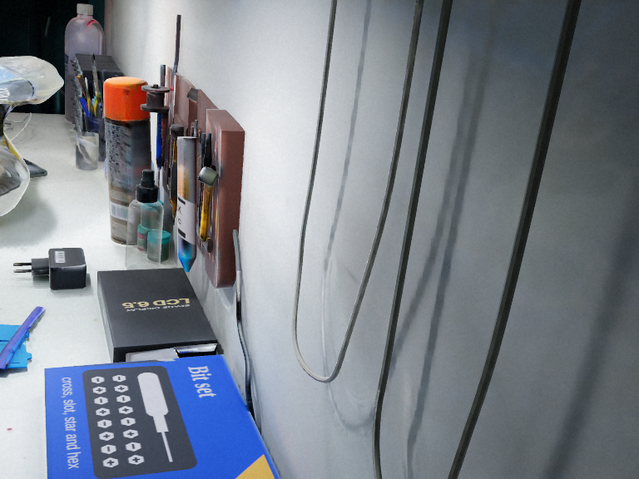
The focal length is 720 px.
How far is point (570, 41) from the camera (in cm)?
21.7
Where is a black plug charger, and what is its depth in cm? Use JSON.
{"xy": [61, 266], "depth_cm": 77.8}
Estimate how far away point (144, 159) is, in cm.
89.9
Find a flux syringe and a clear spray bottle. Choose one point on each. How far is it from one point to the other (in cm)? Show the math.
Flux syringe: pixel (184, 185), depth: about 68.6 cm
Clear spray bottle: pixel (142, 243), depth: about 83.3 cm
Difference in the image plane: about 9.4 cm
Depth difference = 83.3 - 68.6 = 14.7 cm
Total distance = sqrt(difference in the image plane^2 + depth difference^2) = sqrt(9.4^2 + 14.7^2) = 17.4 cm
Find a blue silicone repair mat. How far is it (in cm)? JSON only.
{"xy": [18, 358], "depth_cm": 63.9}
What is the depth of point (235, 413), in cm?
56.3
